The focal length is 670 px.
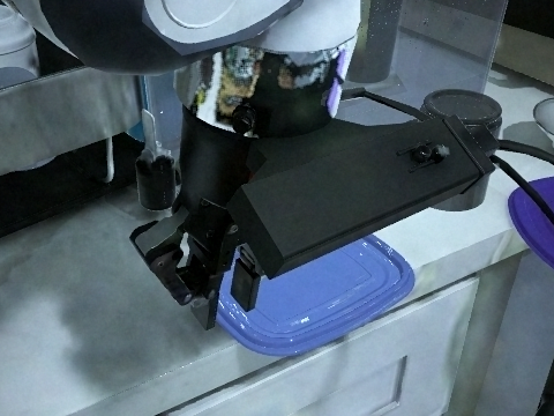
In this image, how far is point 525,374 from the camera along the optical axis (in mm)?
718

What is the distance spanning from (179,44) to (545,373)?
0.60 meters

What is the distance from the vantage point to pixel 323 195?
0.30 meters

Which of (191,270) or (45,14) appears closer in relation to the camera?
(45,14)

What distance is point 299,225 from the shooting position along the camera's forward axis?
0.28 meters

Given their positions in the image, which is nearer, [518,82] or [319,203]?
[319,203]

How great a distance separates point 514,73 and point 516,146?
1.802ft

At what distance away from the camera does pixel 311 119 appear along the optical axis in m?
0.32

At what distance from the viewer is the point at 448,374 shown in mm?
679

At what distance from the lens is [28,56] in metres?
0.56

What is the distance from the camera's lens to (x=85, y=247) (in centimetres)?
54.1

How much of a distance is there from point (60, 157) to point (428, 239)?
35.6 cm

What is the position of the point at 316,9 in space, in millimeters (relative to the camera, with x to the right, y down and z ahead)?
(17, -85, 287)

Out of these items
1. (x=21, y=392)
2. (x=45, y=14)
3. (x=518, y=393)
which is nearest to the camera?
(x=45, y=14)

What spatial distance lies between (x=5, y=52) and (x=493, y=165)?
39.6 cm

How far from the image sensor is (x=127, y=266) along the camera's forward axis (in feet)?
1.72

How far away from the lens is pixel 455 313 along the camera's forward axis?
62.5cm

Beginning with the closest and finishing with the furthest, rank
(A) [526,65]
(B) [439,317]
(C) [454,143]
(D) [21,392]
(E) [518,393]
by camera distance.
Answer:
(C) [454,143]
(D) [21,392]
(B) [439,317]
(E) [518,393]
(A) [526,65]

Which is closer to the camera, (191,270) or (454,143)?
(454,143)

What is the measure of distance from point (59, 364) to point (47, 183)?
0.22 m

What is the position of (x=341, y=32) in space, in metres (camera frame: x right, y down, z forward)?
(0.029, -0.078, 0.301)

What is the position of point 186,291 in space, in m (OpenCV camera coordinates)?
(-0.055, 0.051, 0.407)

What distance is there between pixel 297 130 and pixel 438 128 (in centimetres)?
7.6
